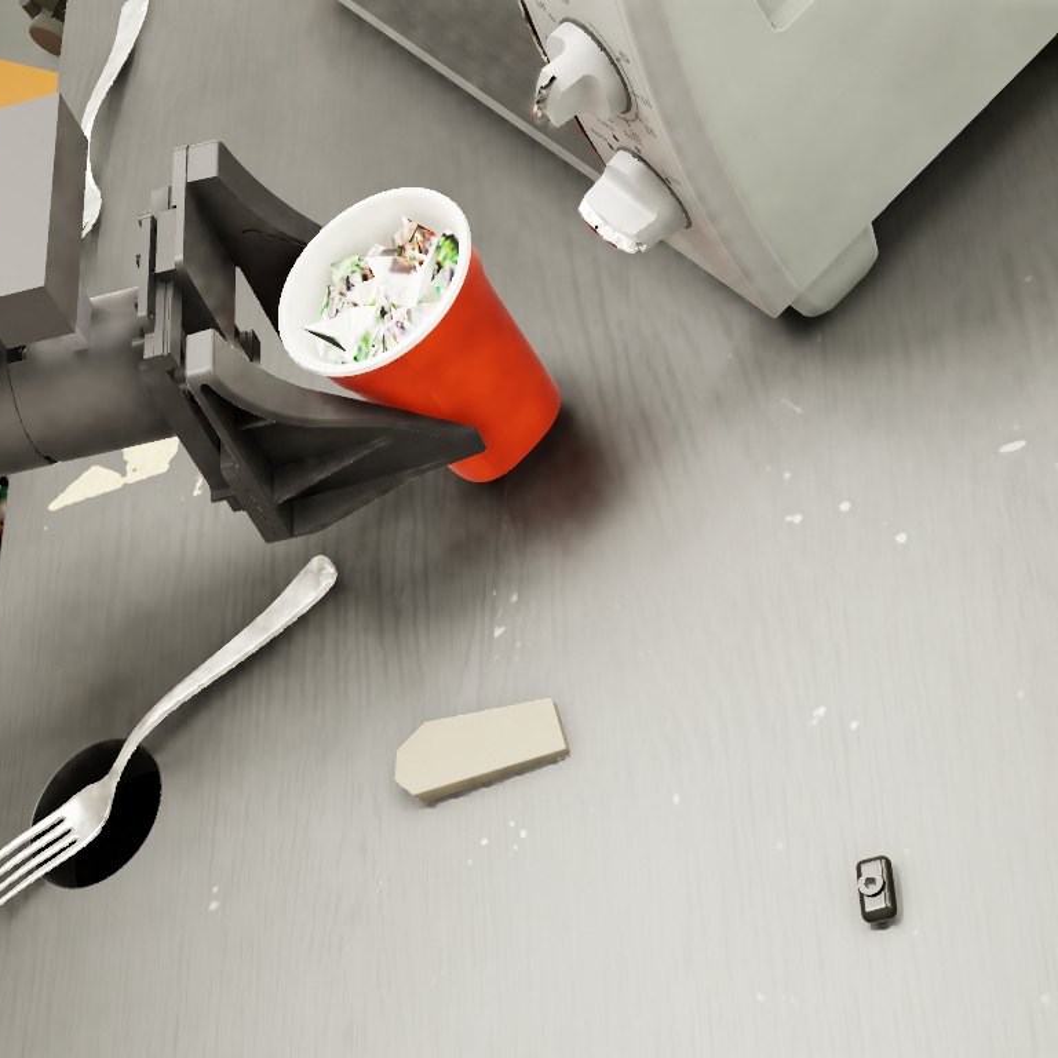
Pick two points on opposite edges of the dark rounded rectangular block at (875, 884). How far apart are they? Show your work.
Physical size ≈ 2.0 cm
Endpoints: (872, 857), (880, 921)
Apparent size = √((880 - 872)² + (921 - 857)²) = 64 px
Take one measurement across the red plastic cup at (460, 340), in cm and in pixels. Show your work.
Physical size ≈ 11.1 cm
Endpoints: (312, 239), (559, 408)
Apparent size = √((559 - 312)² + (408 - 239)²) = 299 px
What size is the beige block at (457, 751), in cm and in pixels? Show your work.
Physical size ≈ 6.5 cm
Endpoints: (395, 772), (560, 717)
Apparent size = √((560 - 395)² + (772 - 717)²) = 174 px
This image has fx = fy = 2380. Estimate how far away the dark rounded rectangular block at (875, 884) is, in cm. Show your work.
Depth = focal length × physical size / apparent size = 2380 × 2.0 / 64 = 74.4 cm
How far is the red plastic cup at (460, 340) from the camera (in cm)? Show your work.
Depth = focal length × physical size / apparent size = 2380 × 11.1 / 299 = 88.4 cm
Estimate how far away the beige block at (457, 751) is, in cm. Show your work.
Depth = focal length × physical size / apparent size = 2380 × 6.5 / 174 = 88.9 cm
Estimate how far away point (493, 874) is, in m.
0.81
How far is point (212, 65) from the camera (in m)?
1.14
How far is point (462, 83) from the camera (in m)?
0.98
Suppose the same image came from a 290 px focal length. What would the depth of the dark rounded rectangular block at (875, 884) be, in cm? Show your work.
Depth = focal length × physical size / apparent size = 290 × 2.0 / 64 = 9.1 cm
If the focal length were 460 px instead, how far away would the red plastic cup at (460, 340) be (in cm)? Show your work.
Depth = focal length × physical size / apparent size = 460 × 11.1 / 299 = 17.1 cm
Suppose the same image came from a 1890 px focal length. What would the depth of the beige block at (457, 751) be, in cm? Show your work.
Depth = focal length × physical size / apparent size = 1890 × 6.5 / 174 = 70.6 cm
